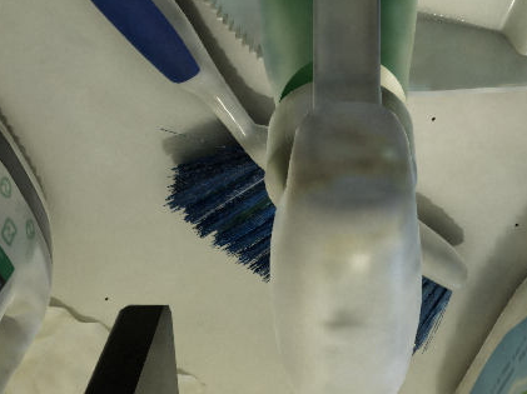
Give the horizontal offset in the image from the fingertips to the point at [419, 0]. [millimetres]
right by 28 millimetres

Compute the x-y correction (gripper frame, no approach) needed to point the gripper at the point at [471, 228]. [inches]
right by 2.6 inches, down by 6.2 inches

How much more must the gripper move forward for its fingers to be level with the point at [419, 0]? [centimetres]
29.8 centimetres

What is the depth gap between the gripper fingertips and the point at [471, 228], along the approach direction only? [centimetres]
35.2 centimetres

